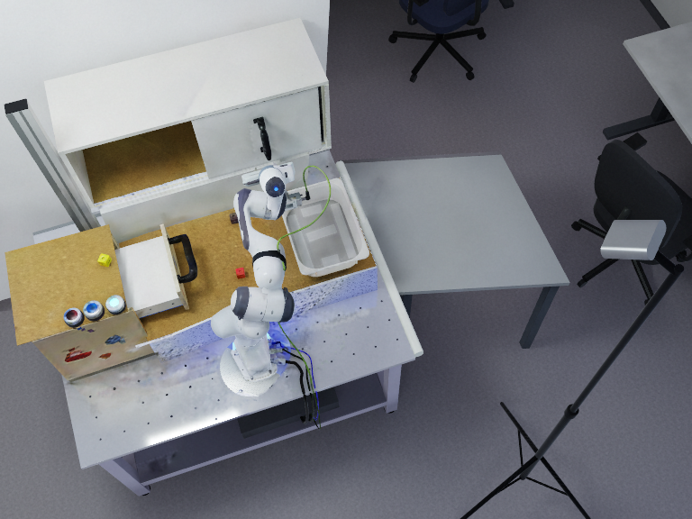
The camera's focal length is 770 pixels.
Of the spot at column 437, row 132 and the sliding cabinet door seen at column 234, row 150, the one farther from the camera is the spot at column 437, row 132.
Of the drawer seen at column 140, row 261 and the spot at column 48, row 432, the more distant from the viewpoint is the spot at column 48, row 432.
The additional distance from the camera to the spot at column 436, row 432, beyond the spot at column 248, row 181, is 100 cm.
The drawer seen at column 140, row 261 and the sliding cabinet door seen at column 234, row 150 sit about 59 cm from each other.
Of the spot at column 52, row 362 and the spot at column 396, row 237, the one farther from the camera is the spot at column 396, row 237.
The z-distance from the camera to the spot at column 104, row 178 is 315 cm.
